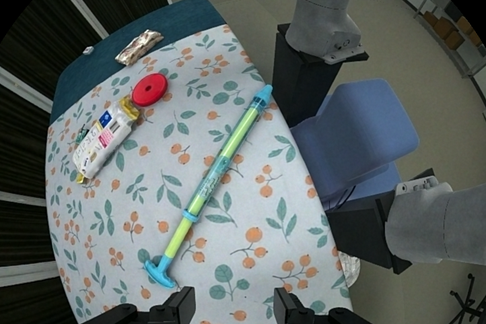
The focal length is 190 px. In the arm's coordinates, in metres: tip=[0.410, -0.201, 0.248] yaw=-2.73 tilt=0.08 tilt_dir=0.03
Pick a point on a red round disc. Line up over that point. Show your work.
Red round disc: at (151, 95)
Going straight down, the gripper lands at: (247, 252)
Gap right in the image ≈ -0.219 m
Gap up in the image ≈ 0.331 m
Image right, in the arm's axes = (cos(yaw), sin(yaw)) = (cos(-2.73), sin(-2.73)) = (-0.916, -0.400)
Image up, in the arm's axes = (-sin(yaw), cos(yaw)) = (0.400, -0.916)
Move = gap right × image right + gap up × image up = -0.219 × (-0.916, -0.400) + 0.331 × (0.400, -0.916) = (0.333, -0.216) m
Goal = tip + move = (0.410, -0.201) + (0.333, -0.216) = (0.743, -0.417) m
Length of the move = √(0.333² + (-0.216)²) = 0.397 m
Lined up before the move (within 0.02 m)? 0.397 ≥ 0.02, so no
